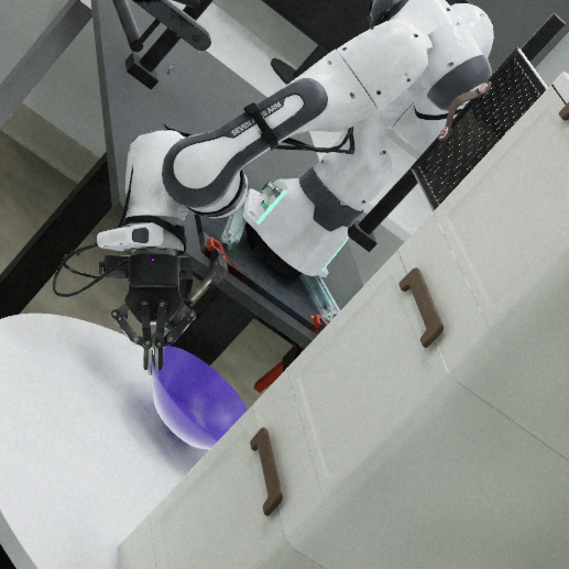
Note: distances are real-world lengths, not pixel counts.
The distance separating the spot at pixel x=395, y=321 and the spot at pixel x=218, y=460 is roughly 31cm.
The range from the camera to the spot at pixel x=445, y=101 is 269cm.
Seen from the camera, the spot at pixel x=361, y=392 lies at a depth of 205cm.
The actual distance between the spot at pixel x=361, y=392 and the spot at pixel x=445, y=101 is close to 76cm.
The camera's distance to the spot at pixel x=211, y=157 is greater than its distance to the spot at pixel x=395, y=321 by 48cm.
